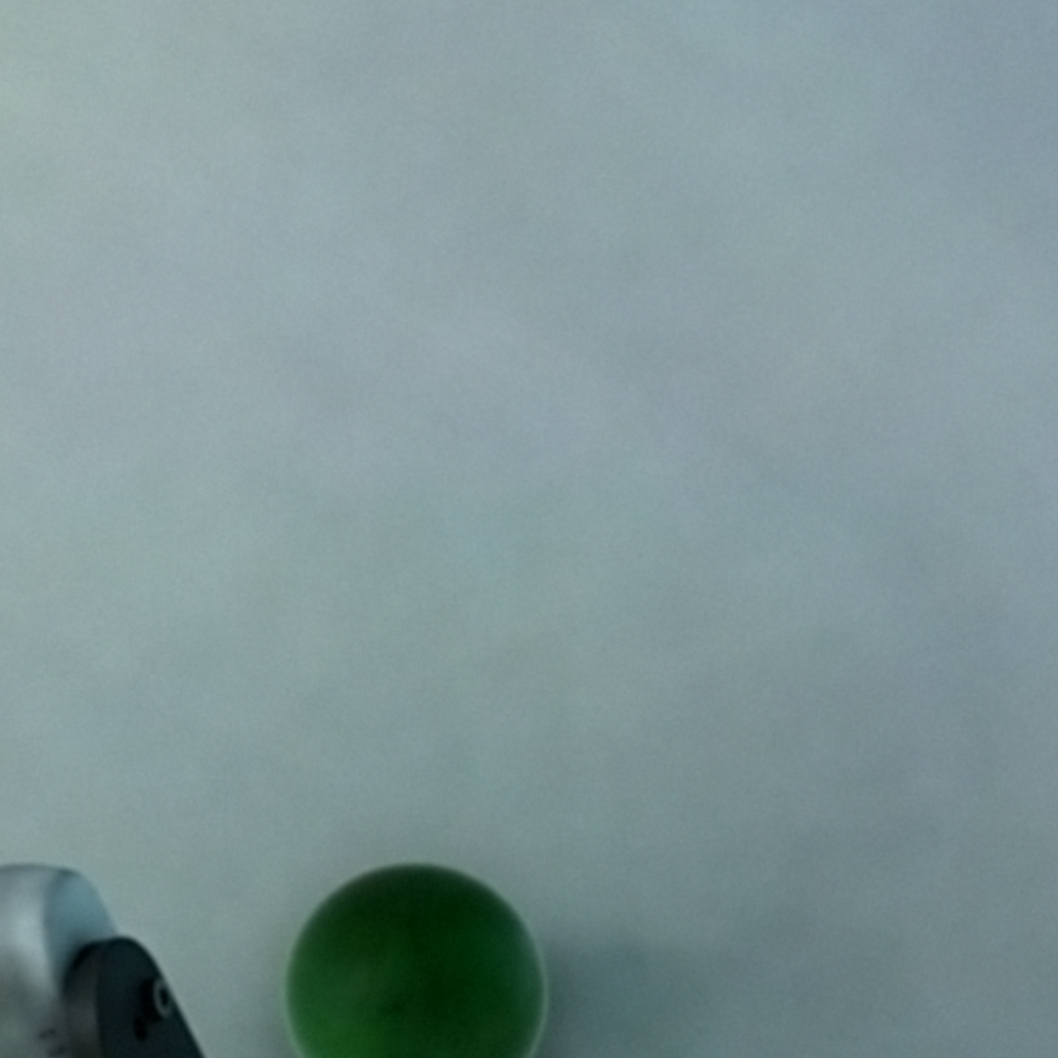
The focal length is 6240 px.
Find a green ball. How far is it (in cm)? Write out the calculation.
Location: (370, 977)
Opposite edges: (282, 994), (547, 994)
Size in the image = 547 - 282 = 265 px
Actual size ≈ 4.4 cm
Distance from the camera = focal length * actual size / size in the image = 6240 * 4.4 / 265 = 103.6 cm
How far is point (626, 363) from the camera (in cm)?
116.3
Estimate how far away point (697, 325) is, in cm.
116.9
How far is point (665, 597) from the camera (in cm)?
112.9
